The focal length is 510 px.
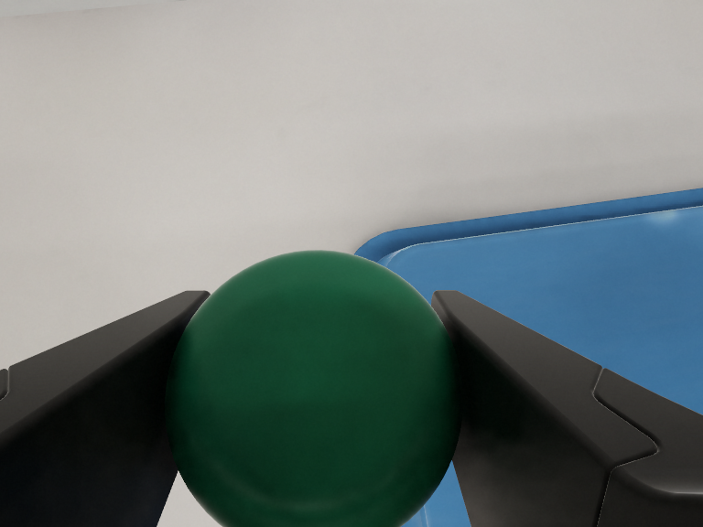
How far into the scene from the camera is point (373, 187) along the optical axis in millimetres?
293

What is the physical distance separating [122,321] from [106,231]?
24.3 cm

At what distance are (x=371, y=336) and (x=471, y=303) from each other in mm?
20

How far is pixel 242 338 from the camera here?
65 mm

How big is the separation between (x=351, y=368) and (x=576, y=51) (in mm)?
324

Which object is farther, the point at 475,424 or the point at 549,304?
the point at 549,304

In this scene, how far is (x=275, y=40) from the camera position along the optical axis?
12.75 inches

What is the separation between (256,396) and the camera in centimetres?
6.3

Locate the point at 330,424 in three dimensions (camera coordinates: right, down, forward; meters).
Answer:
(-0.002, 0.019, 0.062)

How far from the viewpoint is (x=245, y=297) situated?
67 mm

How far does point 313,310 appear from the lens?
0.066 meters

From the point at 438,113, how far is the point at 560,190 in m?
0.083

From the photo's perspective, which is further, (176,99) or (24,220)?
(176,99)

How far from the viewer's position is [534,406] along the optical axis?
0.048 meters

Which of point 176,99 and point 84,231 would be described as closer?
point 84,231

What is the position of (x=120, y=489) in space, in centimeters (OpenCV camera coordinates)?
(-2.6, 2.6, 5.8)

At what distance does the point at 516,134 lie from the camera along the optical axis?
30.2 cm

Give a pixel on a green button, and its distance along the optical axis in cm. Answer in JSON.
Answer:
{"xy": [308, 423], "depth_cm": 6.2}
